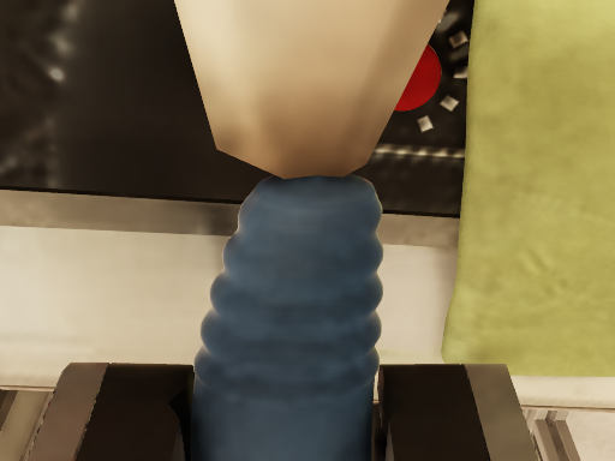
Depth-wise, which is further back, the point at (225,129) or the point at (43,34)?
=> The point at (43,34), by depth.
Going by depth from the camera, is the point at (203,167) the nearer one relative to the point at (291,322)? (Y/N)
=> N
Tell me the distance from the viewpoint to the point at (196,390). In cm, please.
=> I'd estimate 7.6 centimetres.
